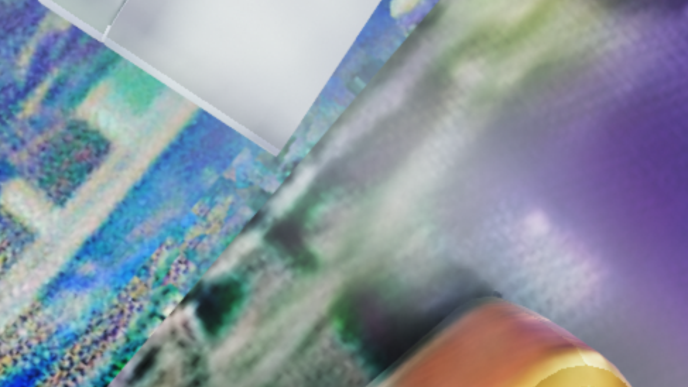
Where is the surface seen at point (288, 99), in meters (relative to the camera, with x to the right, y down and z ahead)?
(-0.006, -0.011, 0.175)

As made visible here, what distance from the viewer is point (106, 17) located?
16.9 centimetres

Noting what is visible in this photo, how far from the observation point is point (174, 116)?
307 mm

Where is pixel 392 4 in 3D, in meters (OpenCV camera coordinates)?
(0.010, -0.040, 0.313)

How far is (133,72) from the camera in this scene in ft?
0.998

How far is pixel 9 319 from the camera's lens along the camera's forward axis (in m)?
0.307

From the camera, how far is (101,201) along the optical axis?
30.7 centimetres

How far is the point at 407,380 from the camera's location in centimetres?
30.3

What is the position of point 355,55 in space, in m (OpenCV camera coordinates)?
(0.002, -0.029, 0.313)

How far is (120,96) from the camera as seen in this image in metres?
0.304

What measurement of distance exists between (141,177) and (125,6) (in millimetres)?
141

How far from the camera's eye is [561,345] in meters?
0.268

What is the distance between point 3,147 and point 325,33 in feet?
0.470

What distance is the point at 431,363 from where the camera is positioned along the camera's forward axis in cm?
30.1
